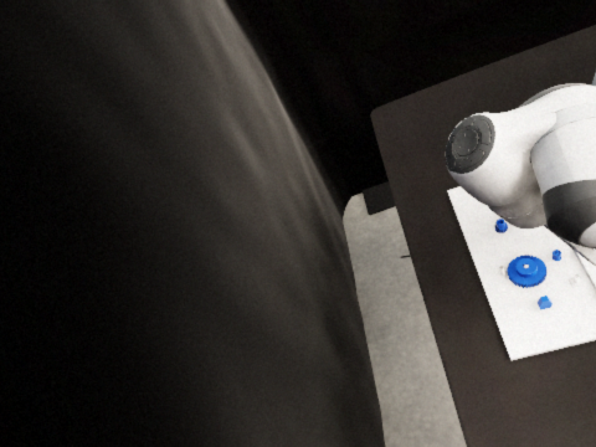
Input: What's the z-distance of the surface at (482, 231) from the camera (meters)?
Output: 0.950m.
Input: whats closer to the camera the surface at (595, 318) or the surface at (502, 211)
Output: The surface at (502, 211).
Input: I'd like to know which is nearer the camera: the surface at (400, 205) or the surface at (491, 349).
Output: The surface at (491, 349).
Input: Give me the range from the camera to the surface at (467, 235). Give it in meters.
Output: 0.958m.
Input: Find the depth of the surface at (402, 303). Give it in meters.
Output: 1.915m.
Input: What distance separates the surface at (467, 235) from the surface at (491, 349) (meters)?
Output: 0.233m.
